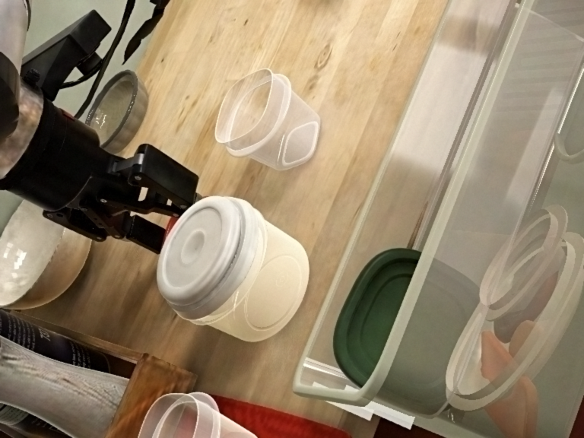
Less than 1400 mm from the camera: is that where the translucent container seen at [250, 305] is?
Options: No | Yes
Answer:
Yes
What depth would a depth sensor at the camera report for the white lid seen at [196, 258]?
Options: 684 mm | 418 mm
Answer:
684 mm
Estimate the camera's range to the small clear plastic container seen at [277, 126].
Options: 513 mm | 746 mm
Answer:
746 mm
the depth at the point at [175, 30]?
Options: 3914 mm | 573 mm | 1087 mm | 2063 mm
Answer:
1087 mm
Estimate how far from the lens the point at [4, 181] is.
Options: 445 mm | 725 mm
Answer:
725 mm
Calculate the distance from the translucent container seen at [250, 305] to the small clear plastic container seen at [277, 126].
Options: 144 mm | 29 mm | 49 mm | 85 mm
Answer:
144 mm
